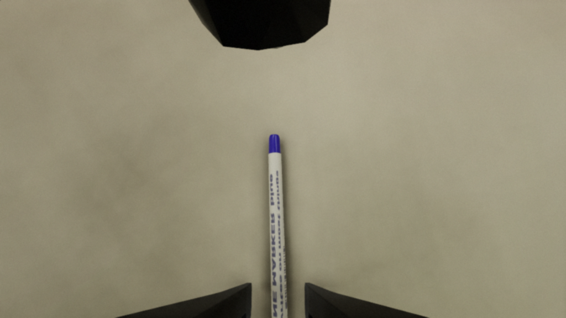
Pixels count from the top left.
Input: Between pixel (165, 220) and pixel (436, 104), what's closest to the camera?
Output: pixel (165, 220)
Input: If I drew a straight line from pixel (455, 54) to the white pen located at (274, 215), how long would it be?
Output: 183 millimeters
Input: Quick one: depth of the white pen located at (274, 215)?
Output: 113 millimeters
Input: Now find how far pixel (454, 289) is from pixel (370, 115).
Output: 113 millimeters
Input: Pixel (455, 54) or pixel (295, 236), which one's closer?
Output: pixel (295, 236)
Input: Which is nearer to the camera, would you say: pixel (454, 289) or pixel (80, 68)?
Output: pixel (454, 289)
